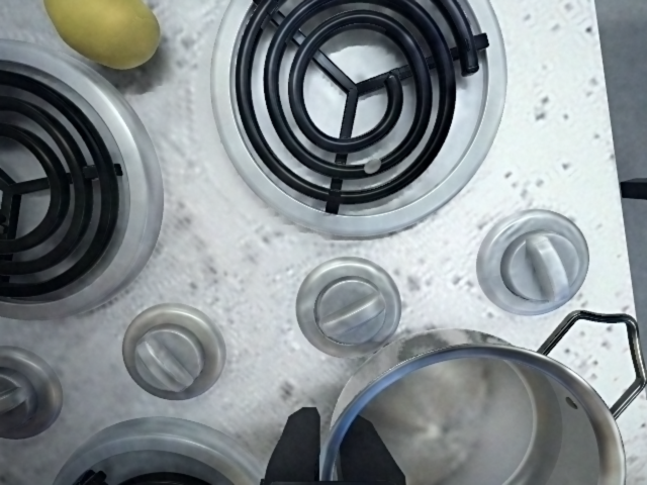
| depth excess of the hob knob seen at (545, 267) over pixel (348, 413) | 0.053 meters |
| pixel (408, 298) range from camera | 0.191 meters |
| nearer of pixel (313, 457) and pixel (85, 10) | pixel (313, 457) |
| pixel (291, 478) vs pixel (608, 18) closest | pixel (291, 478) |
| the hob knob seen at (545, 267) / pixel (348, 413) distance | 0.114 meters |
